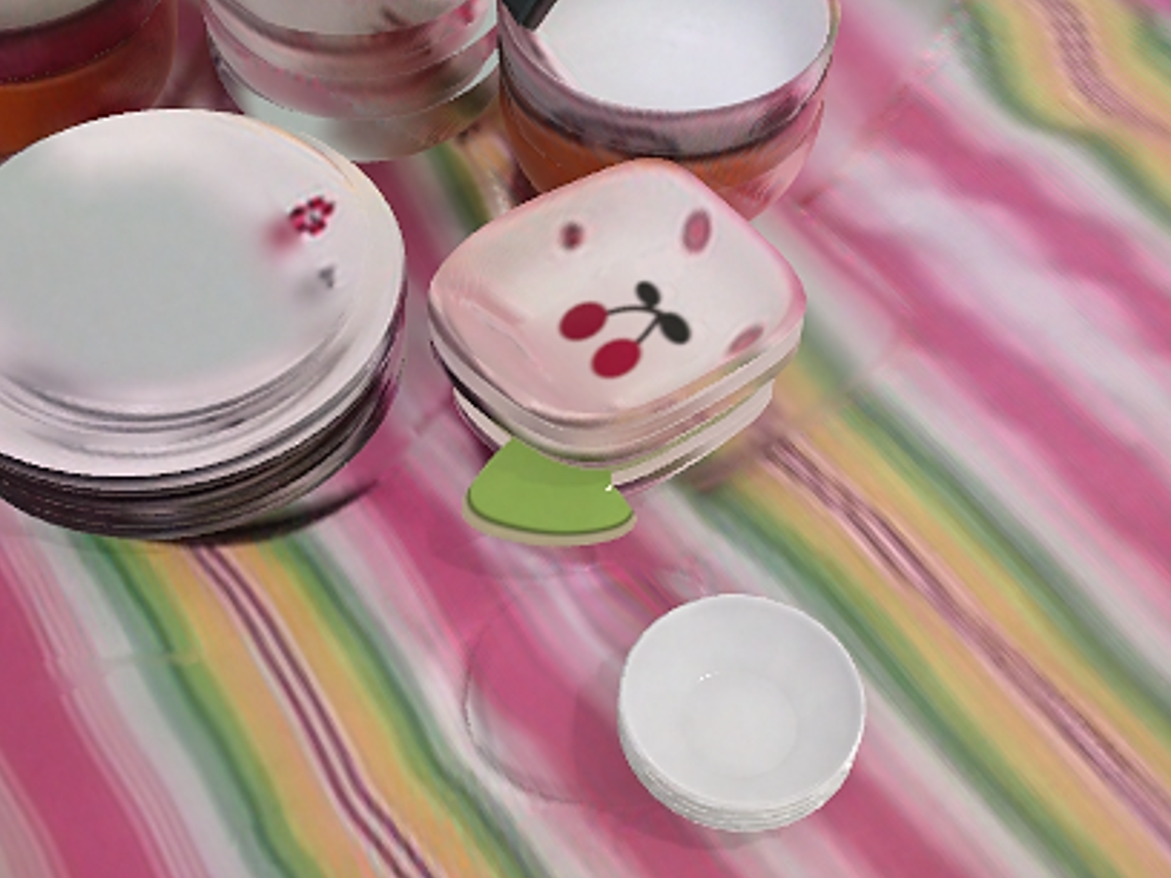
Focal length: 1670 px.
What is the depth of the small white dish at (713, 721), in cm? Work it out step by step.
Actual span: about 7.8 cm
Opposite edges: (619, 702), (863, 702)
Span in pixels = 863 - 619 = 244 px
Distance = focal length * actual span / span in pixels = 1670 * 7.8 / 244 = 53.4 cm
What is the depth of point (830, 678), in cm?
54.5
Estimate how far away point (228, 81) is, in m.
0.69
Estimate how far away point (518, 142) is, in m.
0.66
